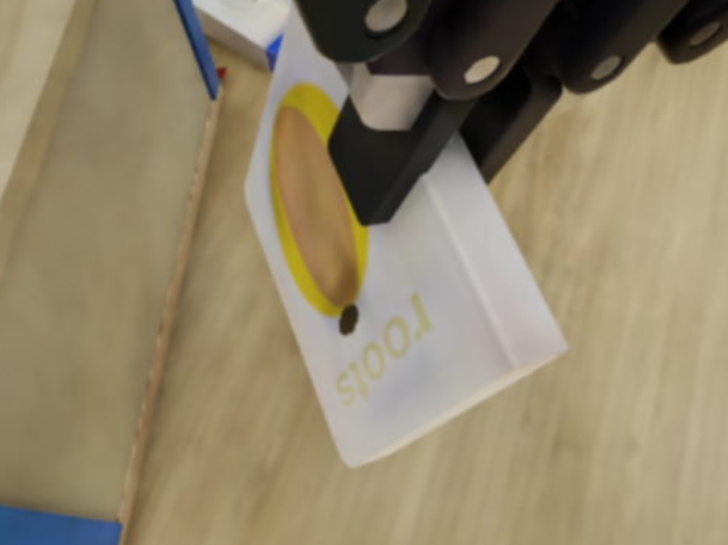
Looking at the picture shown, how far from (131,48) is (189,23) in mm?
61

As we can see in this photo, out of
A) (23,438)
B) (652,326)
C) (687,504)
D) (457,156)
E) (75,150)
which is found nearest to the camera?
(457,156)

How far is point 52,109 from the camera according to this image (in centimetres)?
17.7

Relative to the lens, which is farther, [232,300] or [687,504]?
[232,300]

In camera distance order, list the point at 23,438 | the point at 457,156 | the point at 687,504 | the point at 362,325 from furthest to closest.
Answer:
the point at 687,504, the point at 23,438, the point at 362,325, the point at 457,156

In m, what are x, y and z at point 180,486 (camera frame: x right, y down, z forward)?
(-0.077, 0.090, 0.231)

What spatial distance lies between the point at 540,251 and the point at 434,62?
215 millimetres

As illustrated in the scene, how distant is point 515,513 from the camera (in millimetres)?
220

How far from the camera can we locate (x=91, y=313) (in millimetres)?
199

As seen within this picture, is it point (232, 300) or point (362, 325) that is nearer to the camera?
point (362, 325)

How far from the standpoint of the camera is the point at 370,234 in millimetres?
125

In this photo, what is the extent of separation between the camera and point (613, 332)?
25.6 centimetres

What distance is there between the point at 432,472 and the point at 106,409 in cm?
13.0

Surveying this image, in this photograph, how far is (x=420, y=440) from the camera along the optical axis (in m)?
0.236

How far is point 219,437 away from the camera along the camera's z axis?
0.789 ft

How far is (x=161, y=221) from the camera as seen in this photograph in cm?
25.6

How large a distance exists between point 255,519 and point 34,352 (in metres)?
0.108

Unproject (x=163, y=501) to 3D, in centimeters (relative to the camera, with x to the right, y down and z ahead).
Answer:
(-8.3, 9.6, 22.8)

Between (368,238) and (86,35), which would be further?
(86,35)

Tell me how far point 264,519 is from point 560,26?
0.672ft

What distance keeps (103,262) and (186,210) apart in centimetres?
8.1

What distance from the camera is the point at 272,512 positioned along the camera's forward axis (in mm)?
225

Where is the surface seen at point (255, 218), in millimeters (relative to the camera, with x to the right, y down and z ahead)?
(-36, -17, 191)
